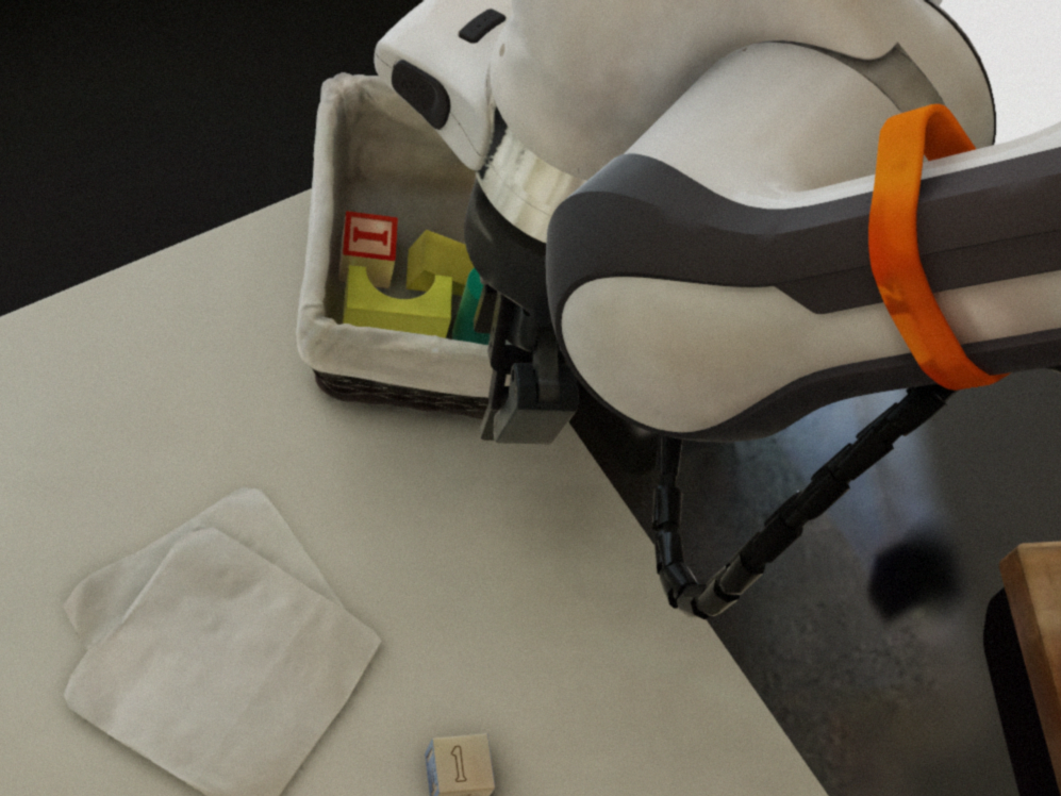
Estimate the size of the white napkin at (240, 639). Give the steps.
True span ~ 12.4 cm
Edge pixels: (157, 765), (285, 572)
Span in pixels = sqrt((285 - 157)**2 + (765 - 572)**2) = 232 px
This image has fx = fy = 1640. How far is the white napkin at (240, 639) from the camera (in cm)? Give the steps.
Depth = focal length * true span / span in pixels = 1640 * 12.4 / 232 = 87.7 cm
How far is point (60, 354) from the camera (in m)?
0.929
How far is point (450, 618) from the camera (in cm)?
91.6
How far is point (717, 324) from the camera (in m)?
0.486
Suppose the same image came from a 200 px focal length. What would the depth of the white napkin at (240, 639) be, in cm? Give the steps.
Depth = focal length * true span / span in pixels = 200 * 12.4 / 232 = 10.7 cm
